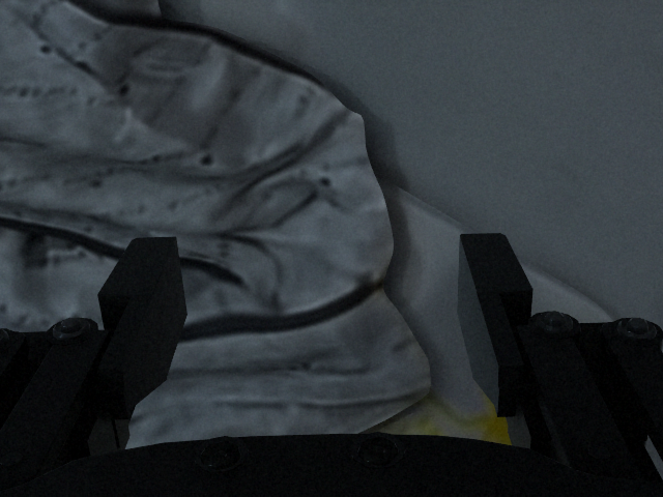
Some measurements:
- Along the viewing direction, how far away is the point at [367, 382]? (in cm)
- The point at [367, 382] sits about 18.4 centimeters away.
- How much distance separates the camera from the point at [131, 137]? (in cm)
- Maybe 20.4 centimeters.
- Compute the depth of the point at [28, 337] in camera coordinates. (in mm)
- Looks like 114 millimeters.
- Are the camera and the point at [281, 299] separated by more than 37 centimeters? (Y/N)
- N
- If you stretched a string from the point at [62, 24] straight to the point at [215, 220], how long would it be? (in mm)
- Around 69 millimeters, point to point.
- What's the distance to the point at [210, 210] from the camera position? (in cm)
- 19.8 centimeters, roughly.
